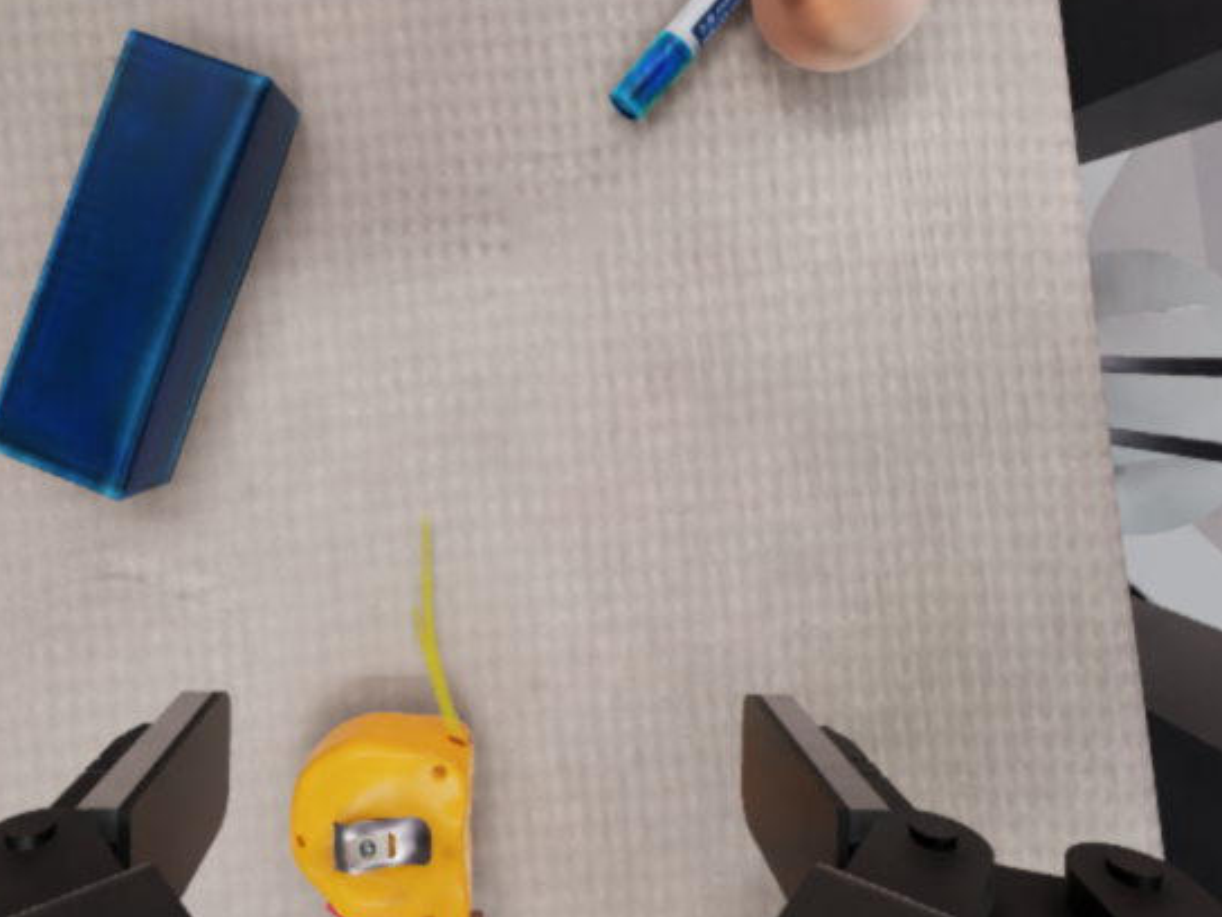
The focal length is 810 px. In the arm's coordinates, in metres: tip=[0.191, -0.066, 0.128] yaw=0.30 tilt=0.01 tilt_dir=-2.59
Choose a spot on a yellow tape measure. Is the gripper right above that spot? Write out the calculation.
Yellow tape measure: pixel (374, 873)
Going straight down, the gripper lands at: (494, 517)
Gap right in the picture: about -0.041 m
Gap up in the picture: about -0.120 m
Picture right, in the arm's axes = (cos(yaw), sin(yaw)) = (cos(0.30), sin(0.30)) = (0.955, 0.296)
Picture up, in the arm's axes = (-sin(yaw), cos(yaw)) = (-0.296, 0.955)
Move = gap right * picture right + gap up * picture up = -0.041 * (0.955, 0.296) + (-0.120) * (-0.296, 0.955) = (-0.004, -0.127) m
Goal = tip + move = (0.191, -0.066) + (-0.004, -0.127) = (0.187, -0.193) m
Length of the move = sqrt((-0.004)^2 + (-0.127)^2) = 0.127 m
Lined up (within 0.02 m)? 0.127 >= 0.02, so no
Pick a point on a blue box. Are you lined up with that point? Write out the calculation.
Blue box: pixel (97, 358)
Going straight down, the gripper lands at: (494, 517)
Gap right in the picture: about -0.138 m
Gap up in the picture: about 0.062 m
Picture right, in the arm's axes = (cos(yaw), sin(yaw)) = (cos(0.30), sin(0.30)) = (0.955, 0.296)
Picture up, in the arm's axes = (-sin(yaw), cos(yaw)) = (-0.296, 0.955)
Move = gap right * picture right + gap up * picture up = -0.138 * (0.955, 0.296) + 0.062 * (-0.296, 0.955) = (-0.150, 0.018) m
Goal = tip + move = (0.191, -0.066) + (-0.150, 0.018) = (0.041, -0.048) m
Length of the move = sqrt((-0.150)^2 + 0.018^2) = 0.151 m
Lined up (within 0.02 m)? 0.151 >= 0.02, so no
